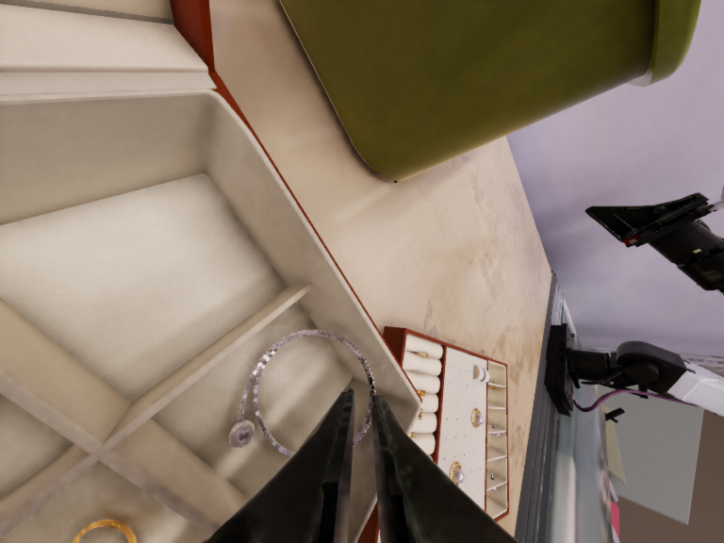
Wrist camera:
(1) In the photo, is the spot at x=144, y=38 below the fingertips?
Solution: No.
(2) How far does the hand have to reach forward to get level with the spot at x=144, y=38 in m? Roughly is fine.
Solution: About 0.03m, forward only.
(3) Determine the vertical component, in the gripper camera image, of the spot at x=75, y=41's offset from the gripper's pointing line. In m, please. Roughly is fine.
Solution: Offset is 0.12m up.
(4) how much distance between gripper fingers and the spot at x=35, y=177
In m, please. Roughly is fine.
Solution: approx 0.13m
